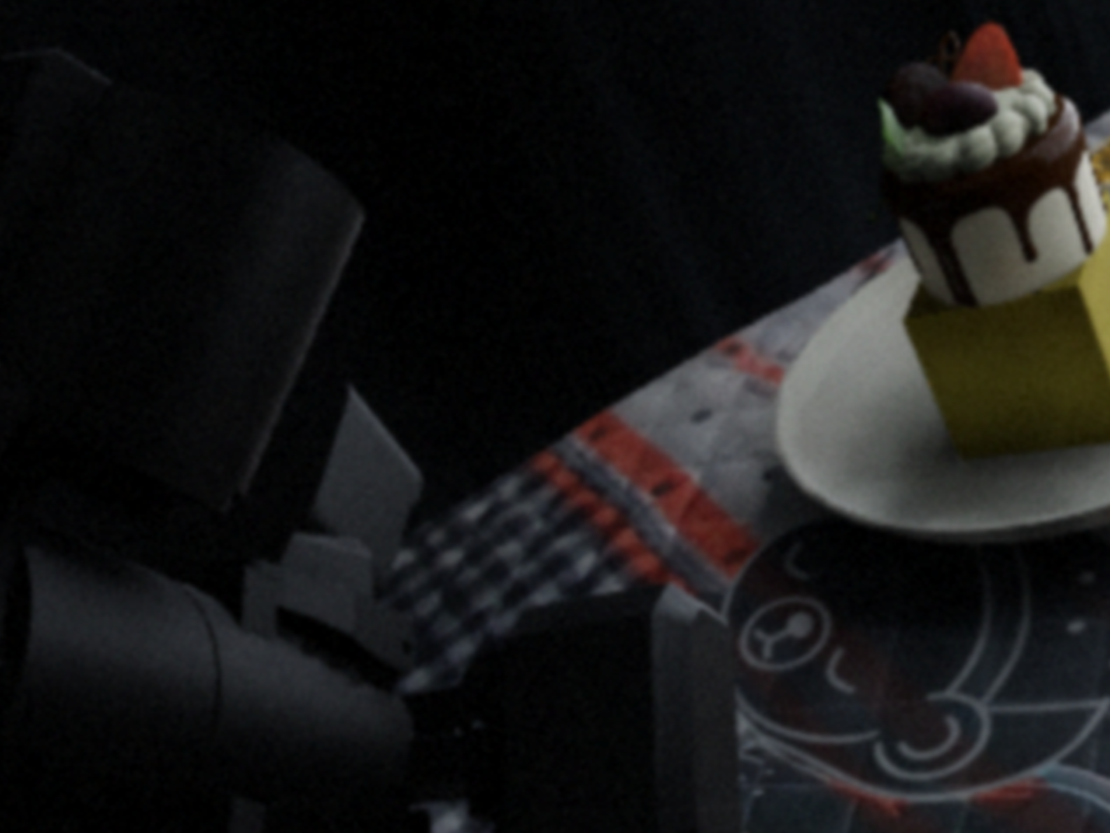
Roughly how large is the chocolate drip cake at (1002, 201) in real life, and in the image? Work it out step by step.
Actual size ≈ 8.3 cm
Edges: (894, 73), (1066, 276)
Size in the image = √((1066 − 894)² + (276 − 73)²) = 266 px
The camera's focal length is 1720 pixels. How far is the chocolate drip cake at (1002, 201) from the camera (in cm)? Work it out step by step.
Distance = focal length × actual size / size in the image = 1720 × 8.3 / 266 = 53.7 cm
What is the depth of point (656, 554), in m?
0.63
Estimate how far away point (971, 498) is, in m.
0.56
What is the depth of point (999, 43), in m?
0.53
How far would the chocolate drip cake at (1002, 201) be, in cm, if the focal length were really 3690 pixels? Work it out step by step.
Distance = focal length × actual size / size in the image = 3690 × 8.3 / 266 = 115.1 cm
